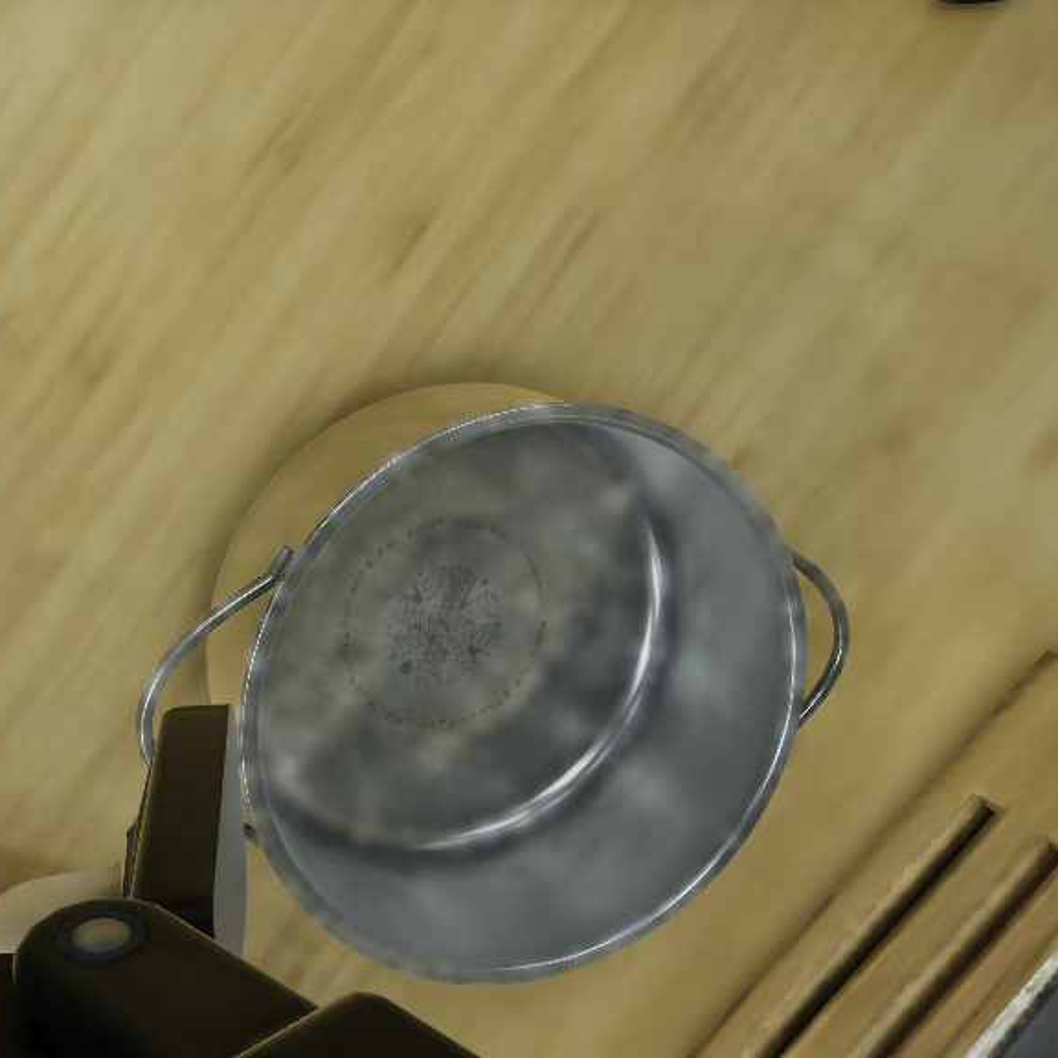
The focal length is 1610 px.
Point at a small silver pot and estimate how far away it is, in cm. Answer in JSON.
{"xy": [450, 577], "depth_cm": 36.3}
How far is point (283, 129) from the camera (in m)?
0.328
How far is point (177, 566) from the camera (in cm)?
34.4
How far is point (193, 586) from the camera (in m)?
0.346
